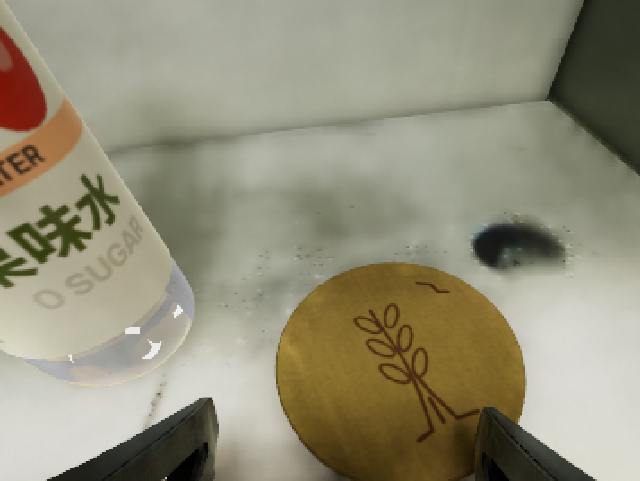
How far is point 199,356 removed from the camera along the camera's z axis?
0.477ft

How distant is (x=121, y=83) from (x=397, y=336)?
0.791ft

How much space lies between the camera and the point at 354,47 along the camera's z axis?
0.256 meters

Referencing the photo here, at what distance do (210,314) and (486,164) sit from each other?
196 mm

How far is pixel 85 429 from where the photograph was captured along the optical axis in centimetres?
12.8

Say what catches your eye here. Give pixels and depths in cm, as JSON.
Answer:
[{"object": "brown coaster", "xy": [352, 372], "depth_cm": 12.0}]

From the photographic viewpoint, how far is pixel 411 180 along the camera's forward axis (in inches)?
8.76

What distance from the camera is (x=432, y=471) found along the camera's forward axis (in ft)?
0.297

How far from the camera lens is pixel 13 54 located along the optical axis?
0.092 meters

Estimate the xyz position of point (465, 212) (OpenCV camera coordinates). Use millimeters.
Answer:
(89, -12, 194)

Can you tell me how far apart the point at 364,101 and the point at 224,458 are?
0.830ft

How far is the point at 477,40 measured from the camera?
259mm

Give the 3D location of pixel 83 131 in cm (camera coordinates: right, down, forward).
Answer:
(-6.1, -2.5, 11.0)

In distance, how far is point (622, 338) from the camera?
122 mm
